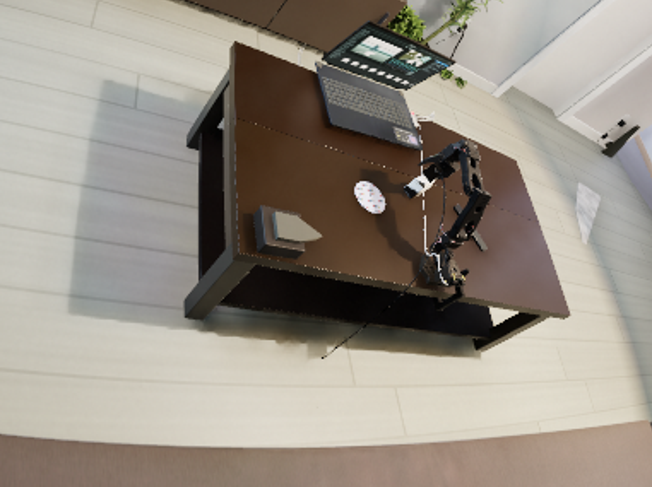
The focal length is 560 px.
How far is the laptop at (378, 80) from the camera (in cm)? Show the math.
Real size ≈ 31.5 cm
Opposite edges: (358, 133), (397, 32)
Size in the image = √((397 − 358)² + (133 − 32)²) = 108 px
Distance from the camera = focal length × real size ÷ size in the image = 560 × 31.5 ÷ 108 = 163.3 cm
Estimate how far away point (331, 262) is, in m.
1.291
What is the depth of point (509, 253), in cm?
182.2
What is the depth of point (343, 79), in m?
1.659
